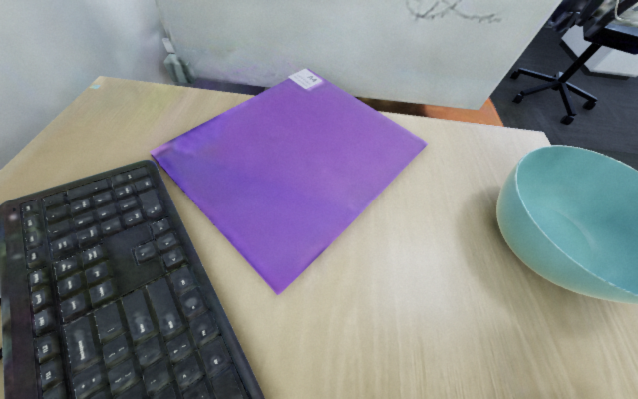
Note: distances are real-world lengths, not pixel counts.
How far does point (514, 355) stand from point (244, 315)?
25.0 centimetres

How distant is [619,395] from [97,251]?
479 millimetres

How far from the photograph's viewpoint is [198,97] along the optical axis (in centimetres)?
38.2

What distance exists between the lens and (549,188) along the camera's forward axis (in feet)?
1.013

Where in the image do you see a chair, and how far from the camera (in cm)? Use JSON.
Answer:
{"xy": [596, 33], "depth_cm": 130.6}

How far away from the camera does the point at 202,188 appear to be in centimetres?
28.7

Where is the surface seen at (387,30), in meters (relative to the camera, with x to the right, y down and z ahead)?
(0.128, -0.317, 0.454)

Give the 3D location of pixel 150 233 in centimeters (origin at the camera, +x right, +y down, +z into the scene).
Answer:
(-16.7, 3.4, 23.9)

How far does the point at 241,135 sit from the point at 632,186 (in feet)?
1.523

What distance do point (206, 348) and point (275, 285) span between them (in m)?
0.073

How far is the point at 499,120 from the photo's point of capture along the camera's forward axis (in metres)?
0.758

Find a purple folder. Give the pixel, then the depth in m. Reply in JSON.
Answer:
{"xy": [314, 146], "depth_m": 0.332}

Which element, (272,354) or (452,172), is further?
(452,172)

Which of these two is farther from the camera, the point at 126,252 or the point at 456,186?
the point at 456,186

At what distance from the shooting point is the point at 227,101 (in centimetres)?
38.2

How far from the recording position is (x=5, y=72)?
12.96 inches

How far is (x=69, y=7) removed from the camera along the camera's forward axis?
1.293 feet

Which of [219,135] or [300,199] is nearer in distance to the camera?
[300,199]

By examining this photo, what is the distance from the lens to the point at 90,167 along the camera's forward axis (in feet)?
0.981
